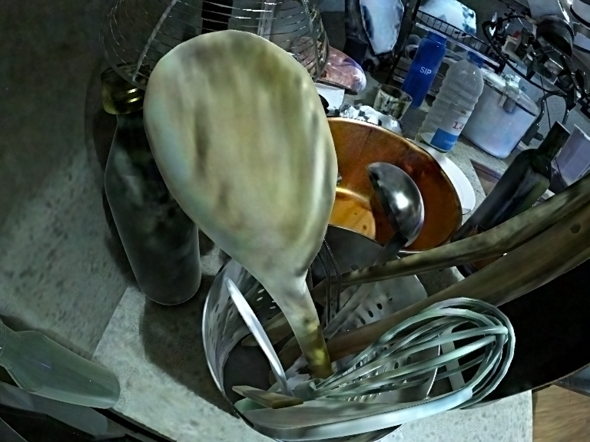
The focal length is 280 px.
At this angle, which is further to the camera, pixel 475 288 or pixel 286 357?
pixel 286 357

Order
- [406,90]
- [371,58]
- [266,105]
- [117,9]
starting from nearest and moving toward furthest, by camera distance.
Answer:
[266,105] < [117,9] < [406,90] < [371,58]

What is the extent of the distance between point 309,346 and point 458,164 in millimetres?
681

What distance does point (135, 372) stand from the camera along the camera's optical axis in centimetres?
22.3

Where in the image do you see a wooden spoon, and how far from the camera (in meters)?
[216,100], 0.064 meters

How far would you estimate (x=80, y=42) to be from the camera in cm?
11.7

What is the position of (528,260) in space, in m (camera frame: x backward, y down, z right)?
(-0.086, 0.016, 0.097)

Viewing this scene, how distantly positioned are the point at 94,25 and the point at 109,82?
64mm

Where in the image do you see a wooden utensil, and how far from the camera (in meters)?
(498, 243), 0.091 meters

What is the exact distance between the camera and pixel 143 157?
159 mm

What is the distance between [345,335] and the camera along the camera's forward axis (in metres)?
0.18

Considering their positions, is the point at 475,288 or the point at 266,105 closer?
the point at 266,105

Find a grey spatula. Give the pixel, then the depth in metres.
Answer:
(342, 413), 0.088 metres

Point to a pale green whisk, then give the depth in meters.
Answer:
(489, 327), 0.074 meters

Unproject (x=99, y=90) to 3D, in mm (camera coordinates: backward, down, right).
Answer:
(-156, -99, -147)

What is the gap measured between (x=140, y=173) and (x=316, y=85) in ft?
2.30

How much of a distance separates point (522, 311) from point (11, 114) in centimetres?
41.6

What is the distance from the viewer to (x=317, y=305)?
17.6cm

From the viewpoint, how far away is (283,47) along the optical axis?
67.0 centimetres

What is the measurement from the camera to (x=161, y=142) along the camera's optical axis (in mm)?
77

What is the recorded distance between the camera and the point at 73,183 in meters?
0.16
